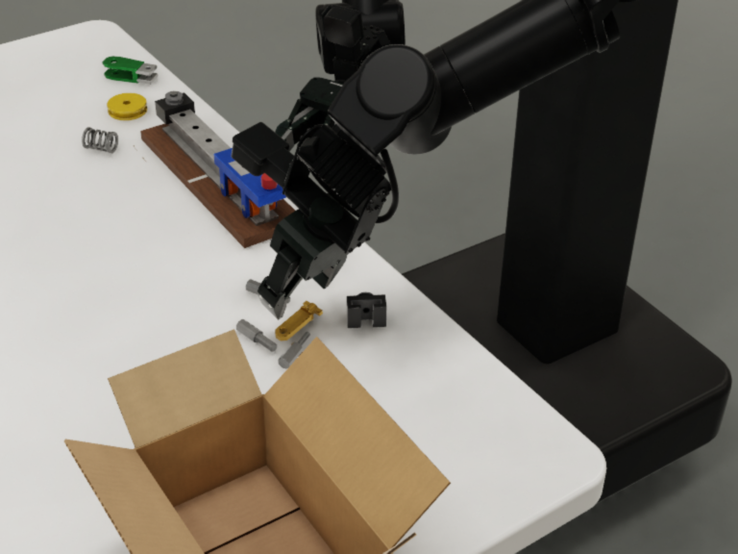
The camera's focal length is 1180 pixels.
Which is nearer in depth, the golden bar seen at (293, 323) or the sheave seen at (122, 107)?

the golden bar

Please report the distance between the lens and the cardboard box seen at (300, 439).

1.07 meters or so.

Which is nearer in depth, the stop seen at (362, 306) or the green bracket seen at (124, 67)?

The stop sits closer.

distance from the stop seen at (362, 306) to the golden bar seen at (293, 323)?

approx 0.08 meters

Would the point at (159, 90) be farther from the viewpoint than the point at (158, 543)?

yes

